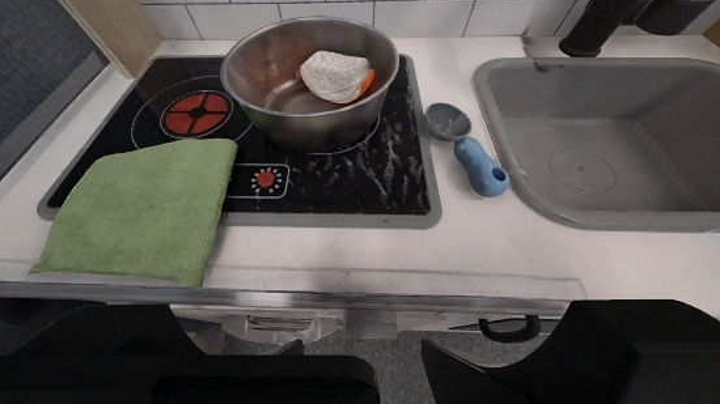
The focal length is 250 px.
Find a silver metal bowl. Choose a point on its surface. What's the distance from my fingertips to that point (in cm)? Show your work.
Where the fingertips would meet: pixel (361, 346), depth ≈ 14.1 cm
Silver metal bowl: pixel (249, 79), depth ≈ 19.5 cm
Ahead = object depth - fingertip depth = 19.5 - 14.1 = 5.4 cm
Right of the fingertips ≈ -8.5 cm
Down from the fingertips ≈ -17.8 cm
Straight-line distance = √(ahead² + right² + down²) = √(5.4² + (-8.5)² + (-17.8)²) = 20.5 cm
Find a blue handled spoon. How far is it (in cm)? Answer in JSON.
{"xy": [471, 156], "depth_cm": 16.8}
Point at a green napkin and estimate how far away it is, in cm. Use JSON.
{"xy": [172, 233], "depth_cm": 15.0}
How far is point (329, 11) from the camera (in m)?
0.261
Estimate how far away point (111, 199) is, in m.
0.163
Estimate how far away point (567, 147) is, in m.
0.274
